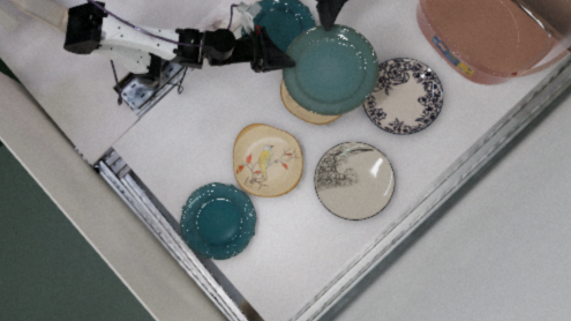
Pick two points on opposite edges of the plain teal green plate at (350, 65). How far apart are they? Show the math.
Actual size ~ 22.6 cm
Edge pixels: (282, 69), (378, 69)
Size in pixels = 378 - 282 = 96 px
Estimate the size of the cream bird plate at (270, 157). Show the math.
Actual size ~ 20.3 cm
Edge pixels: (268, 124), (268, 197)
Size in pixels = 197 - 124 = 73 px
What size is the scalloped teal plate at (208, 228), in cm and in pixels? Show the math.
Actual size ~ 21.3 cm
Edge pixels: (218, 182), (218, 259)
Size in pixels = 259 - 182 = 77 px
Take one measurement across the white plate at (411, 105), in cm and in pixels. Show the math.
Actual size ~ 21.3 cm
Edge pixels: (392, 132), (420, 61)
Size in pixels = sqrt((420 - 392)**2 + (132 - 61)**2) = 76 px
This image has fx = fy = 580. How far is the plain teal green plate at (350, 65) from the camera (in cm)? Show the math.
Distance from the camera = focal length * actual size / size in pixels = 580 * 22.6 / 96 = 136.5 cm
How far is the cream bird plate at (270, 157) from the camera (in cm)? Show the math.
Distance from the camera = focal length * actual size / size in pixels = 580 * 20.3 / 73 = 161.3 cm
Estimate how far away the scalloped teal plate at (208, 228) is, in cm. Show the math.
Distance from the camera = focal length * actual size / size in pixels = 580 * 21.3 / 77 = 160.4 cm
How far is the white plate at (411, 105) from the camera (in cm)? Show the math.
Distance from the camera = focal length * actual size / size in pixels = 580 * 21.3 / 76 = 162.6 cm
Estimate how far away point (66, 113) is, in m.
1.722
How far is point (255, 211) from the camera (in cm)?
159.5
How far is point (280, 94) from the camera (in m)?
1.626
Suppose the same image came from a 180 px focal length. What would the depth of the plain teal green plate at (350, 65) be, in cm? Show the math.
Distance from the camera = focal length * actual size / size in pixels = 180 * 22.6 / 96 = 42.4 cm
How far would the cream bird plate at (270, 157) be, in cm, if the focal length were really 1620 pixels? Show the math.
Distance from the camera = focal length * actual size / size in pixels = 1620 * 20.3 / 73 = 450.5 cm
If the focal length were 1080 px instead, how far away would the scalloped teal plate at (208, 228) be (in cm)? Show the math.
Distance from the camera = focal length * actual size / size in pixels = 1080 * 21.3 / 77 = 298.8 cm
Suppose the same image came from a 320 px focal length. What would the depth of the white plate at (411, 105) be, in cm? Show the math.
Distance from the camera = focal length * actual size / size in pixels = 320 * 21.3 / 76 = 89.7 cm
